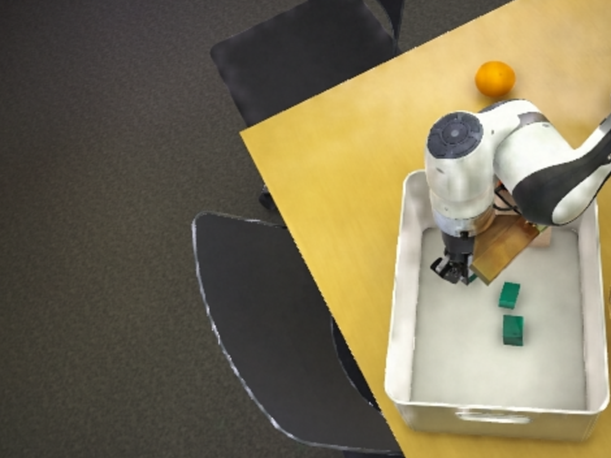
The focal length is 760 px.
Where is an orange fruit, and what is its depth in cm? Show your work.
Location: (498, 73)
Edge pixels: (474, 79), (515, 79)
Size in pixels = 515 - 474 = 41 px
Physical size: about 7.6 cm
Distance = focal length * physical size / size in pixels = 760 * 7.6 / 41 = 140.9 cm
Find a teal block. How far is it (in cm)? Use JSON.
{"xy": [515, 333], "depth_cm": 116.1}
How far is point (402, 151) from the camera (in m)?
1.435
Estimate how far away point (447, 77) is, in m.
1.515
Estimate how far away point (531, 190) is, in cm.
92.6
